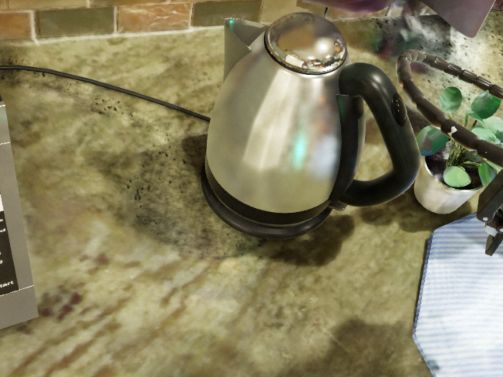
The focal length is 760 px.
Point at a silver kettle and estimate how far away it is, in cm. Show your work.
Position in the image: (263, 124)
Opposite edges: (209, 126), (406, 109)
Size in the image = √((406 - 209)² + (126 - 109)²) = 198 px
Real size ≈ 20.5 cm
Distance from the camera = focal length × real size / size in the image = 760 × 20.5 / 198 = 78.7 cm
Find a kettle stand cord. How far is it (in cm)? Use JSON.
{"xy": [156, 100], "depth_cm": 93.3}
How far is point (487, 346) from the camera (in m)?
0.769
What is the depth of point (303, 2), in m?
1.060
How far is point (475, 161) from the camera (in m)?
0.861
